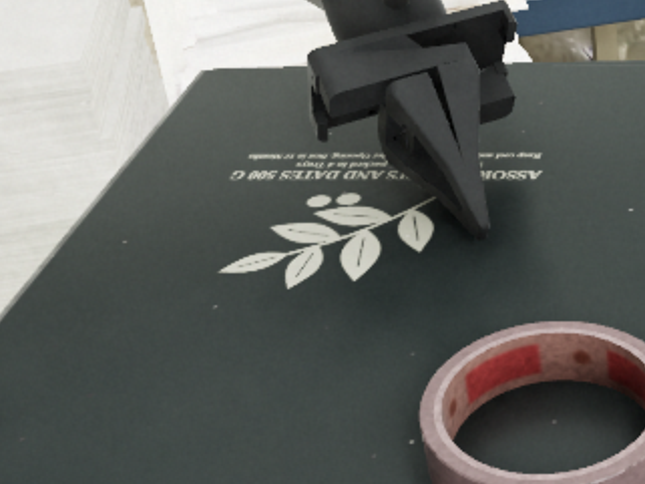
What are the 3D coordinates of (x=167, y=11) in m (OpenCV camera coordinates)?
(-0.245, -0.378, 2.169)

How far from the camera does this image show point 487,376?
495mm

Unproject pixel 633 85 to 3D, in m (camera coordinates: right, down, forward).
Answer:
(0.176, -0.090, 0.707)

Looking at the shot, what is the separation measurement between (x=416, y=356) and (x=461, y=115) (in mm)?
124

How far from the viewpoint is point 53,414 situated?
548mm

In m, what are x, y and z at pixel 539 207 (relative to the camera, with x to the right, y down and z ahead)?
(0.105, -0.017, 0.615)

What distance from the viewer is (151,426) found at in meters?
0.529

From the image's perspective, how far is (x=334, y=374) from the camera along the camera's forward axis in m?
0.534

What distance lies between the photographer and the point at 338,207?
648mm

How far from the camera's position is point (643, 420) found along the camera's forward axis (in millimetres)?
473

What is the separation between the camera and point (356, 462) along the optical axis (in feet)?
1.595

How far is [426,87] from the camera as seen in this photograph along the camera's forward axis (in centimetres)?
59.2

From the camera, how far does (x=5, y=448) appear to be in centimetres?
53.5
